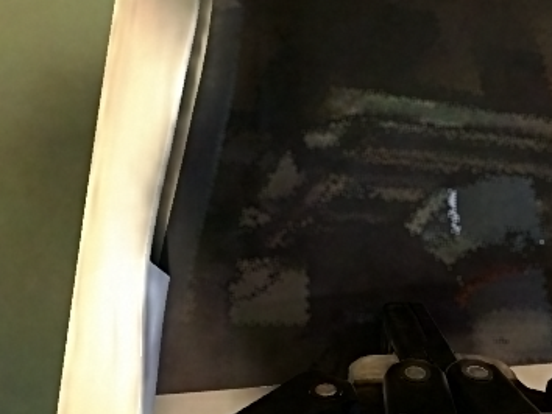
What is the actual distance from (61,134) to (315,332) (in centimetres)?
47.5

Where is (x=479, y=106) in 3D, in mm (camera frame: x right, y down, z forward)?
(65, -32, 195)

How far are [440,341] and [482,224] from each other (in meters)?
0.053

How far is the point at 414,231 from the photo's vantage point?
0.184m

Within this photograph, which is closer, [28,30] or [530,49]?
[530,49]

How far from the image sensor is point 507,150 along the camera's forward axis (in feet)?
0.610

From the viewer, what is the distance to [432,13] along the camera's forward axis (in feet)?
0.711

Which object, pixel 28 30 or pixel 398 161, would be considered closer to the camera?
pixel 398 161

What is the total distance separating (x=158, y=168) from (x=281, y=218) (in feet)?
0.138

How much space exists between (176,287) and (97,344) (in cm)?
2.9

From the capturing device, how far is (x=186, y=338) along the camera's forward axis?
192mm

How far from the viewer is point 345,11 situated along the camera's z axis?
229 millimetres

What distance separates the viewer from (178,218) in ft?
0.691

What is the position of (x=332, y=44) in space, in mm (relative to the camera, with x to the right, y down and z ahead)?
(21, -59, 224)

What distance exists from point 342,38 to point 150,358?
0.129 metres

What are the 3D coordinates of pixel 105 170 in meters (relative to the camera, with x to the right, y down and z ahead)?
(-0.058, -0.013, 0.215)

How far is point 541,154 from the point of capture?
0.597 feet

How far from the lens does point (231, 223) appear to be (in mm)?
204

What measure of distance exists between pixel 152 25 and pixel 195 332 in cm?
11.3

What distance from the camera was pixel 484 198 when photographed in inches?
7.16
